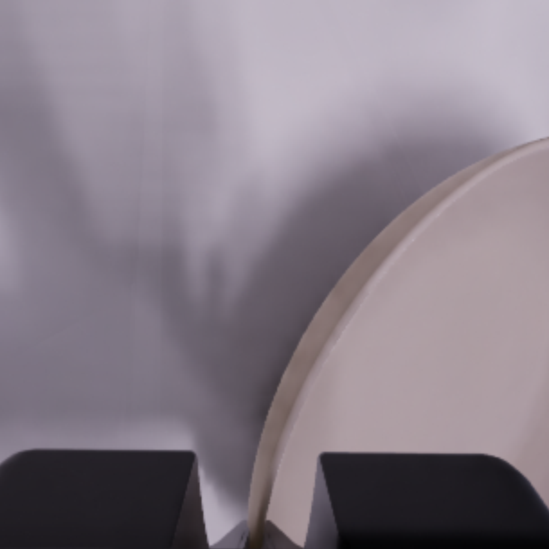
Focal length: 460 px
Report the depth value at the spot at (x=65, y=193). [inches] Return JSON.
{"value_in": 5.1}
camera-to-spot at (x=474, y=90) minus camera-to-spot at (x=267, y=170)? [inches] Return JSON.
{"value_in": 1.6}
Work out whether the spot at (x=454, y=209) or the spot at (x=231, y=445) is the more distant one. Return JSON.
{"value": "spot at (x=231, y=445)"}
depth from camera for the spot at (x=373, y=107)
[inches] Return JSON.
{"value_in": 7.0}
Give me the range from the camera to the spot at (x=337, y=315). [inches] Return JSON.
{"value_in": 4.5}
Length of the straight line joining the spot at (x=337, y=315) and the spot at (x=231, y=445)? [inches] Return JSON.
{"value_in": 4.2}
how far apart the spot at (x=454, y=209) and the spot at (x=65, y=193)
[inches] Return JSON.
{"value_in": 5.0}
